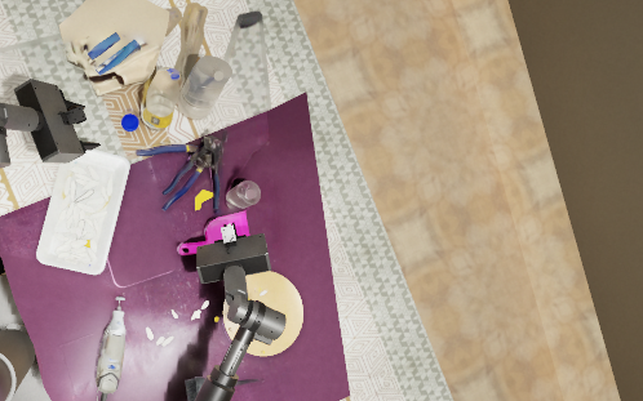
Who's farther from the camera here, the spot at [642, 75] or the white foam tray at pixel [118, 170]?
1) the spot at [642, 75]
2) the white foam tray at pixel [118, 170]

1

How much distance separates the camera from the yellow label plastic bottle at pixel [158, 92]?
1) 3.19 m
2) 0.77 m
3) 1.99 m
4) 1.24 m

4

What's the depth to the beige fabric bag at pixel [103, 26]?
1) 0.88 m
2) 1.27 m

2

